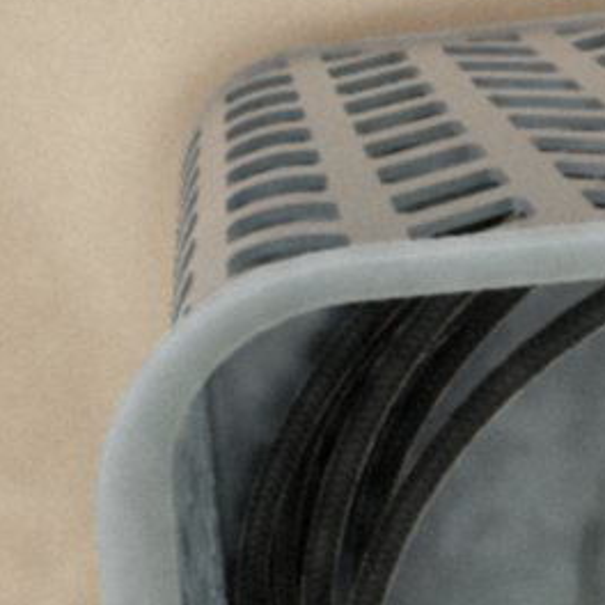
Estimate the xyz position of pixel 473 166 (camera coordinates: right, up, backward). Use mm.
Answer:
(18, 14, -180)

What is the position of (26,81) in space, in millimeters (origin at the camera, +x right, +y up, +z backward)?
(-43, 35, -260)

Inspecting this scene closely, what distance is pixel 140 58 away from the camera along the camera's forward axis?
261mm

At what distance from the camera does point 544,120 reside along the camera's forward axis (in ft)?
0.659

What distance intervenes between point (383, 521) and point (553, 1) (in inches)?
3.39

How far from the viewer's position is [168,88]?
26.4cm

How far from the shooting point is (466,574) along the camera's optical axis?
0.955 feet

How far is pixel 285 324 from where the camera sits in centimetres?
27.2

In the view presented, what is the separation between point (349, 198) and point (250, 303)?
38mm

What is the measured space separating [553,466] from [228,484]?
5.4cm

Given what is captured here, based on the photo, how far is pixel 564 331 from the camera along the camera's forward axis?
233 mm

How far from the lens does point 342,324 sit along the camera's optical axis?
0.273 metres

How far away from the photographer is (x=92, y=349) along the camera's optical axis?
0.908ft
